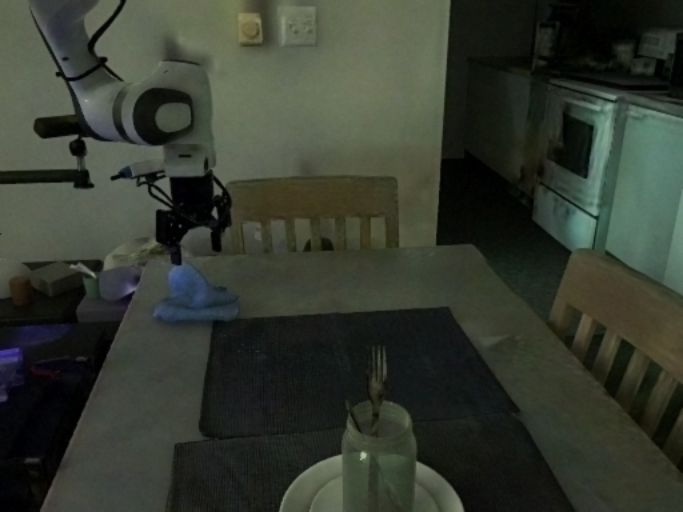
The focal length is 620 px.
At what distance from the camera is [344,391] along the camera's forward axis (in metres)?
0.913

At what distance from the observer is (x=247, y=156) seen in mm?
2176

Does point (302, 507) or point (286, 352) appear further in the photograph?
point (286, 352)

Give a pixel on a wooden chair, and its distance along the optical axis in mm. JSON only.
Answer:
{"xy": [610, 299], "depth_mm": 1035}

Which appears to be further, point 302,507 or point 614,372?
point 614,372

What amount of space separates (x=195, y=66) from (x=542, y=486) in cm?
79.2

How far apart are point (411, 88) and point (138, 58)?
91.1 cm

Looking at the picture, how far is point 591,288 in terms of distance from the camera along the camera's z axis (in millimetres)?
1076

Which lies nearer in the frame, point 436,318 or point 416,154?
point 436,318

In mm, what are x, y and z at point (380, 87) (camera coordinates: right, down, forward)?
(135, -577, 2137)

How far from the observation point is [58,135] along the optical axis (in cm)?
114.6

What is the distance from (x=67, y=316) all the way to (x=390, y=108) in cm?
124.0

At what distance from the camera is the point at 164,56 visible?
202.8 centimetres

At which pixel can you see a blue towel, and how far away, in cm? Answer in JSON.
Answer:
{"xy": [187, 296], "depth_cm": 115.3}

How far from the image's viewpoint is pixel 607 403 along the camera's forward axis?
0.889m

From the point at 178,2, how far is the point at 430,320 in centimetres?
142.5

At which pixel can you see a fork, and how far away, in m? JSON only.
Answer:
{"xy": [375, 396], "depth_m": 0.641}

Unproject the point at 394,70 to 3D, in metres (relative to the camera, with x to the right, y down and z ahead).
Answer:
(0.179, -0.632, 2.120)

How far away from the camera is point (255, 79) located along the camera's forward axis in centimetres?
208.4

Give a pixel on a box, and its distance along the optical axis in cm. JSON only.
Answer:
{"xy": [43, 280], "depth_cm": 192.2}

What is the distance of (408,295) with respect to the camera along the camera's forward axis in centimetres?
122.4
